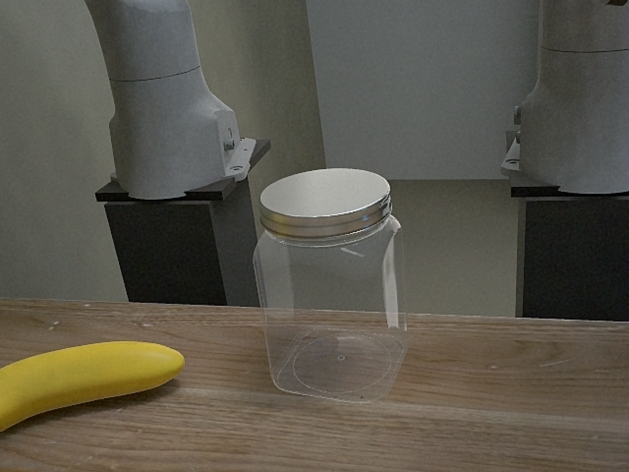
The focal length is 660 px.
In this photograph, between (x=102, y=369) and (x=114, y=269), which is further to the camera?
(x=114, y=269)

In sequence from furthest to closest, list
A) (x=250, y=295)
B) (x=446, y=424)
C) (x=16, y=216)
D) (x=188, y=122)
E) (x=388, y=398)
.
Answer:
(x=16, y=216) > (x=250, y=295) > (x=188, y=122) > (x=388, y=398) > (x=446, y=424)

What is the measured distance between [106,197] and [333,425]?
522 millimetres

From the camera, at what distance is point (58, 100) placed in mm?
1368

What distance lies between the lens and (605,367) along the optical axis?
1.406 feet

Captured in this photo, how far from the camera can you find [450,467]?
36.5cm

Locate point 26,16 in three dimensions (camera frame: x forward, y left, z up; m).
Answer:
(1.278, 0.562, 0.428)

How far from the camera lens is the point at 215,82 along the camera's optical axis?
2.08m

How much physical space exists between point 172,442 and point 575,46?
0.52 metres

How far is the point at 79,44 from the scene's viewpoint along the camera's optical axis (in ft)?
4.70

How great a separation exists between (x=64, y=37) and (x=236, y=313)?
3.539ft

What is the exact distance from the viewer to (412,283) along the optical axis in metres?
2.30

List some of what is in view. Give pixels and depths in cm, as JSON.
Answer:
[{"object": "clear jar", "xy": [357, 309], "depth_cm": 38.9}, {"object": "yellow banana", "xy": [98, 375], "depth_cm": 43.3}]

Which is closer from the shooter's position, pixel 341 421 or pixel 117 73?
pixel 341 421

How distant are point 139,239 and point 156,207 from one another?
0.179ft

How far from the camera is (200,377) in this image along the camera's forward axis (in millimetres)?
465

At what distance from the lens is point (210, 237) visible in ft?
2.62

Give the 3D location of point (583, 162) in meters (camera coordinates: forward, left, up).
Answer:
(0.668, -0.274, 0.075)
